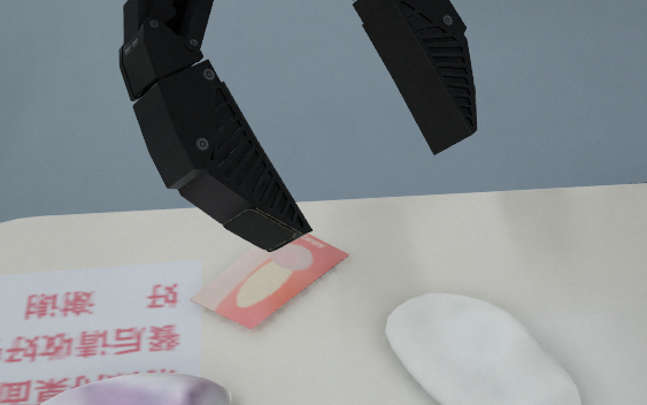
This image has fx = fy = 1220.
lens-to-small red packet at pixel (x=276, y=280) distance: 625mm.
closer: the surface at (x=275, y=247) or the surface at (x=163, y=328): The surface at (x=275, y=247).
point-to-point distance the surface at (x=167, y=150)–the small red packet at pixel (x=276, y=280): 194mm.
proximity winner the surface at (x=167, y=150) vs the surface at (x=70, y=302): The surface at (x=167, y=150).
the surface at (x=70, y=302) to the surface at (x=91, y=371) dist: 53mm.
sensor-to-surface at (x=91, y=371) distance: 586mm.
